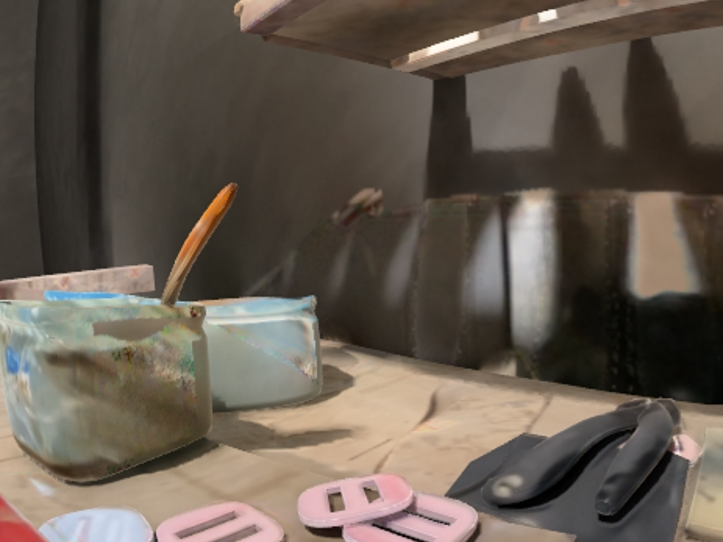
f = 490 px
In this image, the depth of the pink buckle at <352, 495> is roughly 18 cm.
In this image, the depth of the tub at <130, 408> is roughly 21 cm.
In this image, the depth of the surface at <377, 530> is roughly 15 cm.
